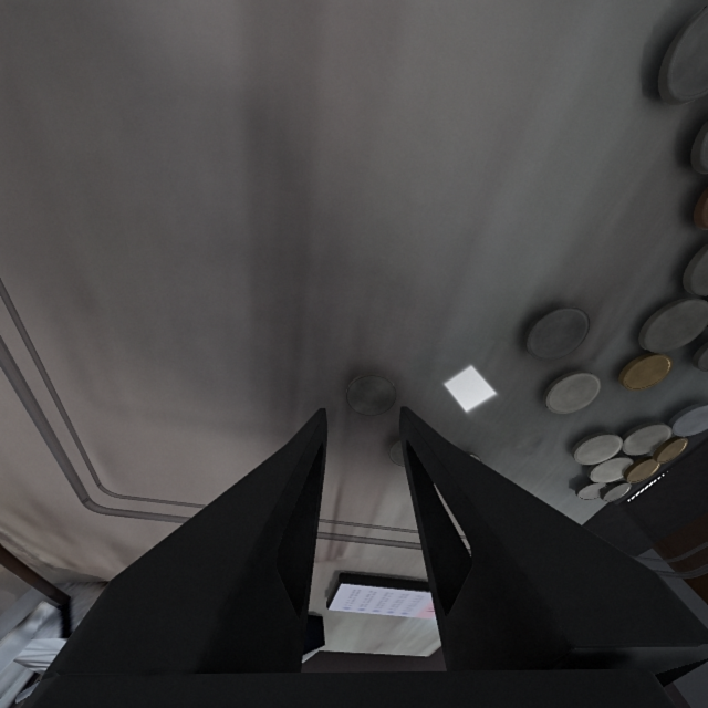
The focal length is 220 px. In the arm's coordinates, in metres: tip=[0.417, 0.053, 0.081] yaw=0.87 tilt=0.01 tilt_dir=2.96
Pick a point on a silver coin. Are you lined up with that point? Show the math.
Silver coin: at (363, 399)
Going straight down, the gripper lands at: (362, 407)
Gap right in the picture ≈ 0.000 m
Gap up in the picture ≈ 0.004 m
Picture right, in the arm's axes = (cos(yaw), sin(yaw)) = (cos(0.87), sin(0.87)) = (0.645, 0.764)
Picture up, in the arm's axes = (-sin(yaw), cos(yaw)) = (-0.764, 0.645)
Move = gap right * picture right + gap up * picture up = 0.000 * (0.645, 0.764) + 0.004 * (-0.764, 0.645) = (-0.003, 0.003) m
New position = tip + move = (0.417, 0.053) + (-0.003, 0.003) = (0.414, 0.056) m
Distance to move = sqrt((-0.003)^2 + 0.003^2) = 0.004 m
Lined up (within 0.02 m)? 0.004 < 0.02, so yes
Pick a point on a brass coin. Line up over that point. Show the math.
Brass coin: at (631, 376)
Going straight down, the gripper lands at: (362, 407)
Gap right in the picture ≈ 0.127 m
Gap up in the picture ≈ 0.015 m
Picture right, in the arm's axes = (cos(yaw), sin(yaw)) = (cos(0.87), sin(0.87)) = (0.645, 0.764)
Picture up, in the arm's axes = (-sin(yaw), cos(yaw)) = (-0.764, 0.645)
Move = gap right * picture right + gap up * picture up = 0.127 * (0.645, 0.764) + 0.015 * (-0.764, 0.645) = (0.070, 0.107) m
New position = tip + move = (0.417, 0.053) + (0.070, 0.107) = (0.487, 0.160) m
Distance to move = sqrt(0.070^2 + 0.107^2) = 0.128 m
Lined up before the move (within 0.02 m)? 0.128 >= 0.02, so no
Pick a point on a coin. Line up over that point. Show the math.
Coin: at (590, 451)
Going straight down, the gripper lands at: (362, 407)
Gap right in the picture ≈ 0.131 m
Gap up in the picture ≈ -0.036 m
Picture right, in the arm's axes = (cos(yaw), sin(yaw)) = (cos(0.87), sin(0.87)) = (0.645, 0.764)
Picture up, in the arm's axes = (-sin(yaw), cos(yaw)) = (-0.764, 0.645)
Move = gap right * picture right + gap up * picture up = 0.131 * (0.645, 0.764) + (-0.036) * (-0.764, 0.645) = (0.112, 0.077) m
New position = tip + move = (0.417, 0.053) + (0.112, 0.077) = (0.529, 0.130) m
Distance to move = sqrt(0.112^2 + 0.077^2) = 0.136 m
Lined up before the move (within 0.02 m)? 0.136 >= 0.02, so no
